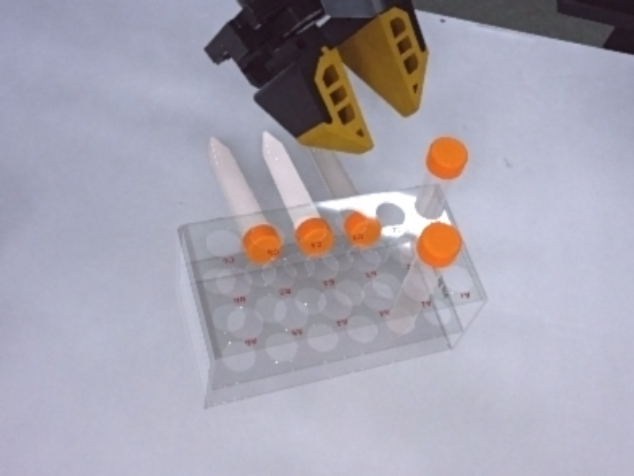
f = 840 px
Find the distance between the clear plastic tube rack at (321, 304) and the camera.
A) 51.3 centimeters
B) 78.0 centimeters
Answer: A
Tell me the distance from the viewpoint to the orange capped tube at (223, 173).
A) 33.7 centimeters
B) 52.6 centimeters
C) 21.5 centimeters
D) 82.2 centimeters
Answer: B
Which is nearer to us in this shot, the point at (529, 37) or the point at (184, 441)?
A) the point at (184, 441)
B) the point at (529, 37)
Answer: A
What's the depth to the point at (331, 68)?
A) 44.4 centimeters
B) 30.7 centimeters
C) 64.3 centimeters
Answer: A
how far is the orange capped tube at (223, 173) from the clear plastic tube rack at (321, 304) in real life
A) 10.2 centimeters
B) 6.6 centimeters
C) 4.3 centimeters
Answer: A
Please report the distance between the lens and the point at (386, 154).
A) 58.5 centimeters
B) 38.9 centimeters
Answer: A
